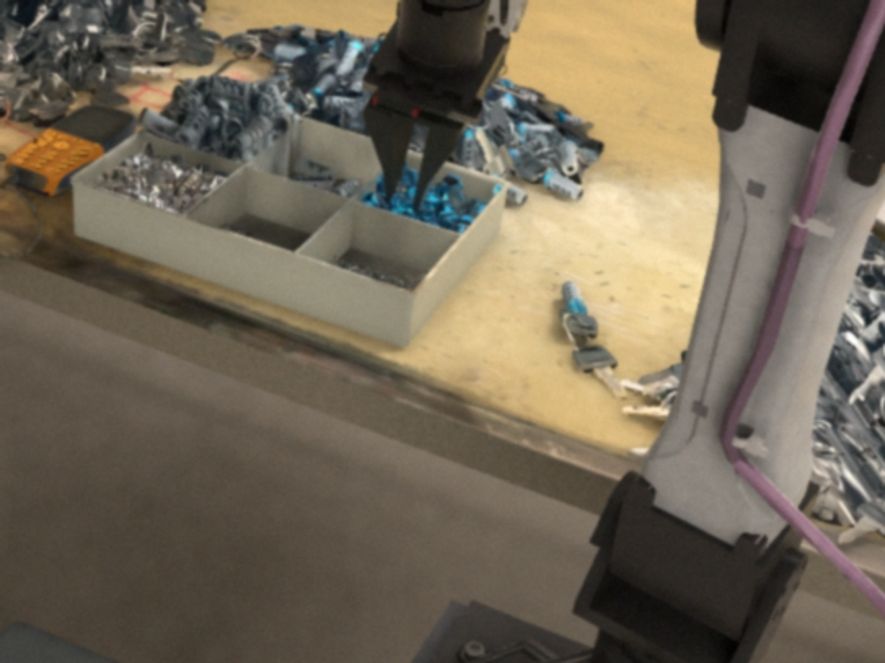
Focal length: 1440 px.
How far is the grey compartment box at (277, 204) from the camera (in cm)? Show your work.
Physical span ≈ 26.6 cm
Edges: (112, 149), (469, 268)
Span in pixels = √((469 − 112)² + (268 − 149)²) = 376 px
Distance = focal length × physical span ÷ span in pixels = 1440 × 26.6 ÷ 376 = 101.9 cm
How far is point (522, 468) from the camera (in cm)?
88.5
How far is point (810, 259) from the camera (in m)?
0.508
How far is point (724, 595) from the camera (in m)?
0.611
